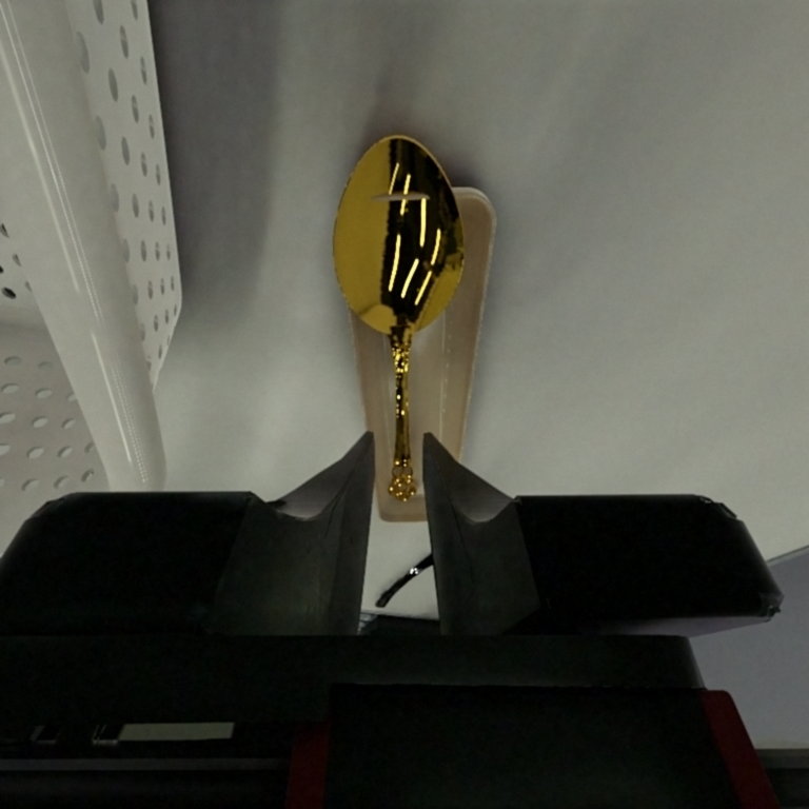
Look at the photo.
What's the left-right separation from the fingertips to the point at 156,208? Tell me briefly.
=> Around 2.6 inches left.
Find which of the point at 389,179 and the point at 353,274 is closer to the robot's fingertips. Tell me briefly.
=> Should be the point at 353,274.
Tell me whether the jaws would still fall short of the gold utensil seen at 394,280 once pushed 2 inches along their axis. Answer yes or no.
=> No.
How much reach is still needed along the approach axis to get level with the point at 156,208? Tell me briefly.
=> Approx. 0.9 inches.
